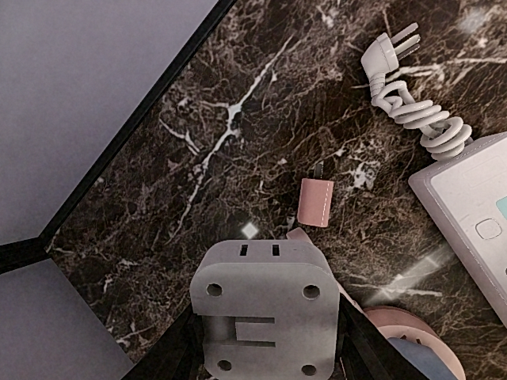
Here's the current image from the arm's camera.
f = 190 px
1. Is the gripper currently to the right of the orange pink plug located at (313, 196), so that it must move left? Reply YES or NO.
NO
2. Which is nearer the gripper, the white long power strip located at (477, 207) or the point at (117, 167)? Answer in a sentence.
When the point at (117, 167) and the white long power strip located at (477, 207) are compared by distance to the fingertips, the closer is the white long power strip located at (477, 207).
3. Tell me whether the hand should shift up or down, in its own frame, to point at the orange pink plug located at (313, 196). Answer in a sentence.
For pointing at the orange pink plug located at (313, 196), the required vertical shift in the gripper's frame is up.
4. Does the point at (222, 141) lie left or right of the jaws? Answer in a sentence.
Measured against the claw, the point at (222, 141) lies left.
